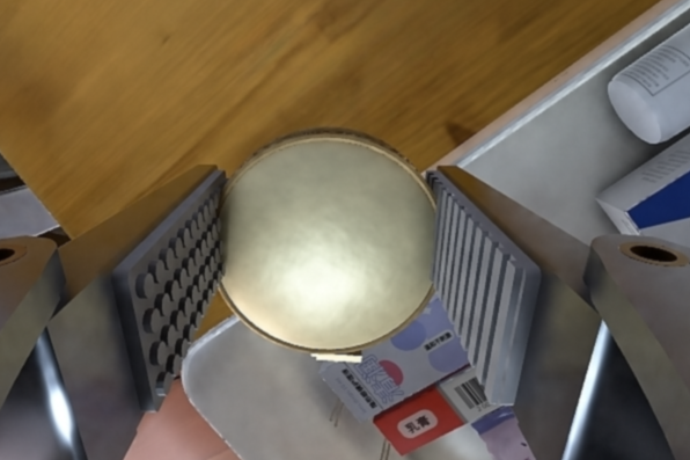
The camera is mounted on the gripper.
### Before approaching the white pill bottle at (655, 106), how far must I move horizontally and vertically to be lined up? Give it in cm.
Right: 12.1 cm, up: 1.9 cm.

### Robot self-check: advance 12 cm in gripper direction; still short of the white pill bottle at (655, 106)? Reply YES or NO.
NO.

